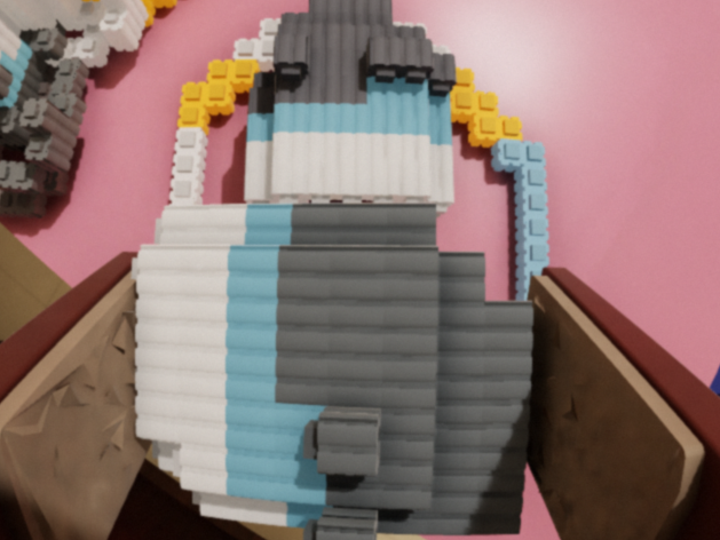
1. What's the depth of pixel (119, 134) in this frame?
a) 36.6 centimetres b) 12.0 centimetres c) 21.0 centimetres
b) 12.0 centimetres
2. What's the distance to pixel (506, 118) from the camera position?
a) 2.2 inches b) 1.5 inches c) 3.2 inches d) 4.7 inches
d) 4.7 inches
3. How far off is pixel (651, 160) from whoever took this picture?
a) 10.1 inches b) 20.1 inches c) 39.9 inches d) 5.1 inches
d) 5.1 inches
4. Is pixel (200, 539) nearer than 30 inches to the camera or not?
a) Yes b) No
a) Yes
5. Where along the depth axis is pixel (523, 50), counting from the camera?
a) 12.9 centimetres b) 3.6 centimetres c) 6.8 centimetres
a) 12.9 centimetres
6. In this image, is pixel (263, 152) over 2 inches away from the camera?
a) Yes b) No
a) Yes
